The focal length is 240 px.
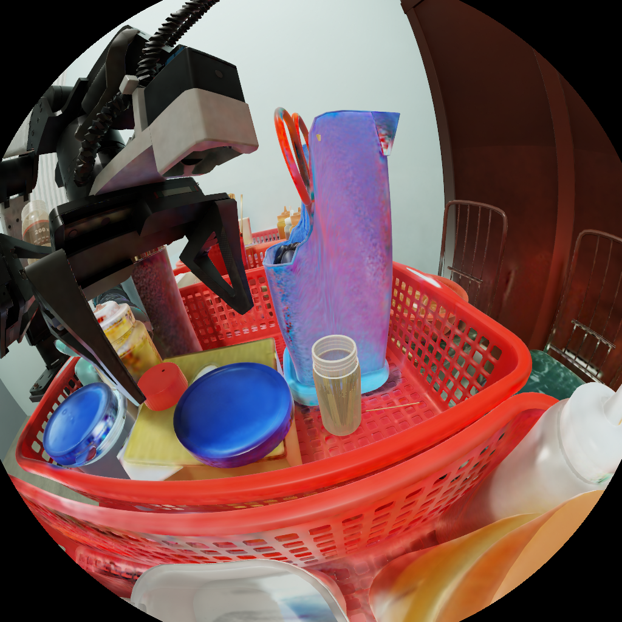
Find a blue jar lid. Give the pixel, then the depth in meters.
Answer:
(232, 411), 0.128 meters

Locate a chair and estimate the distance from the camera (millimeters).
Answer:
(543, 377), 407 millimeters

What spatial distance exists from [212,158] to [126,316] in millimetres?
160

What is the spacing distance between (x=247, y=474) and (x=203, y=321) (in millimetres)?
298

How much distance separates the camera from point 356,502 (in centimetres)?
7.2

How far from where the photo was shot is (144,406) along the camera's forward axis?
0.15 m

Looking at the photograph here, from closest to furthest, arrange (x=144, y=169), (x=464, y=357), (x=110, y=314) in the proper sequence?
1. (x=144, y=169)
2. (x=110, y=314)
3. (x=464, y=357)

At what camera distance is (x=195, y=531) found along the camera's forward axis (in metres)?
0.06

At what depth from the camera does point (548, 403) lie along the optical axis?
3.11 inches

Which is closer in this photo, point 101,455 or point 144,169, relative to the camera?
point 144,169

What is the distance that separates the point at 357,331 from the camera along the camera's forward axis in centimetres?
23.1

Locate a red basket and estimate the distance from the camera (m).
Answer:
(425, 438), 0.091 m

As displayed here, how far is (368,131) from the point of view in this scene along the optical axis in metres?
0.14

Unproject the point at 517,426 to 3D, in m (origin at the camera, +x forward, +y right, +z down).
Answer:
(0.092, 0.123, 0.069)

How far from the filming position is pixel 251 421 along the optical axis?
0.12 metres

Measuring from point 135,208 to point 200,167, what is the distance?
5.1 cm

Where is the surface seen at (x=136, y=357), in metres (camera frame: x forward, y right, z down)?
(0.167, -0.153, 0.041)

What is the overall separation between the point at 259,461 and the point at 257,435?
0.02 meters

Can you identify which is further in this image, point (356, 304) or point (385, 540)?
point (356, 304)

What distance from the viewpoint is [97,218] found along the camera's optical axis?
0.08 meters
